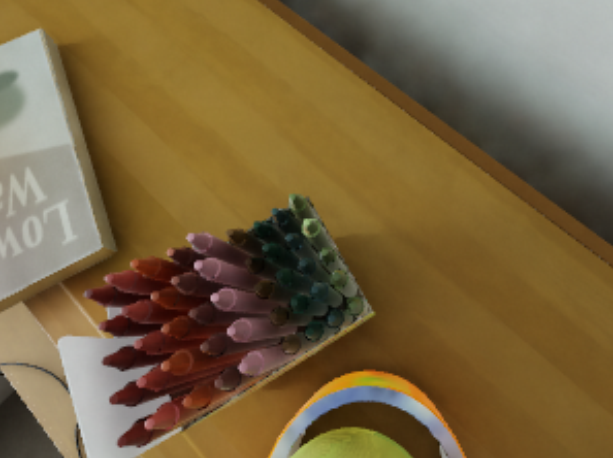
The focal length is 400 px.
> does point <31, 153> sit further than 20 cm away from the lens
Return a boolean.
true
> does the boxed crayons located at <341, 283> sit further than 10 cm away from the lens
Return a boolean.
true
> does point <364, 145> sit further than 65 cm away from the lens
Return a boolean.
false
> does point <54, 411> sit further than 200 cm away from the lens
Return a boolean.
false
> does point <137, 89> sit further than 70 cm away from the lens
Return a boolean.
false
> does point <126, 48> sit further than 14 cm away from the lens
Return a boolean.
true
